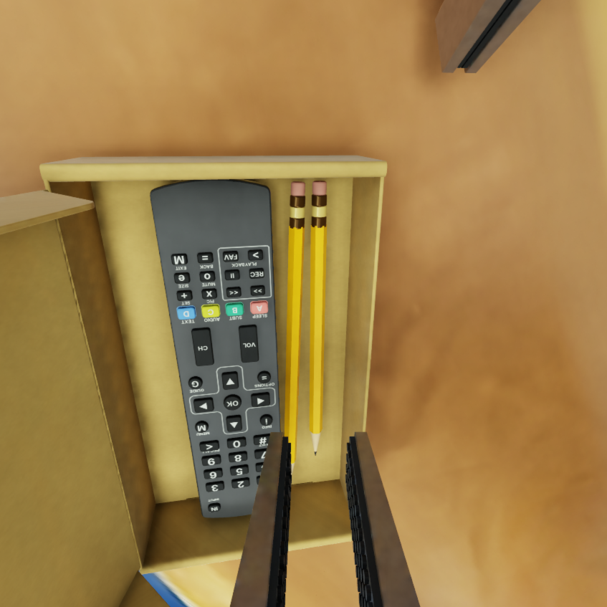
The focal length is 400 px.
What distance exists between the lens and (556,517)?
32.3 cm

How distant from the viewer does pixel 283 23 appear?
0.541 feet

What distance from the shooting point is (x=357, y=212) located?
18.6cm

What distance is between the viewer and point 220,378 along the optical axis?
7.86 inches

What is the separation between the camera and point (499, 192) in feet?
0.681

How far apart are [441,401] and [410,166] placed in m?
0.148

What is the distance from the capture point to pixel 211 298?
7.11 inches

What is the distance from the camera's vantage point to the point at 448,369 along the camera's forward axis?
0.247m

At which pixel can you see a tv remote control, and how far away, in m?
[239,400], 0.205 m

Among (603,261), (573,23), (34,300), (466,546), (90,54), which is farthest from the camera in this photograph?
(466,546)

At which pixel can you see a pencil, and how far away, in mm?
(320, 186), 183 mm

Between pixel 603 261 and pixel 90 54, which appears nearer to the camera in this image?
pixel 90 54

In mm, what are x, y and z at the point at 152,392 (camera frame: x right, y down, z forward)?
(-82, 48, 219)

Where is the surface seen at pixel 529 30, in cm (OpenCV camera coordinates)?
(10.2, -12.3, 18.0)

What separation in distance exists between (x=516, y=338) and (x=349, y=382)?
0.363ft

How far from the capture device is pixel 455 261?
21.9cm

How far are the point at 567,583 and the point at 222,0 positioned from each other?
1.670ft

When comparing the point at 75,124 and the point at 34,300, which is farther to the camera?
the point at 75,124

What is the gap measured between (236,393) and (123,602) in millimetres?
111
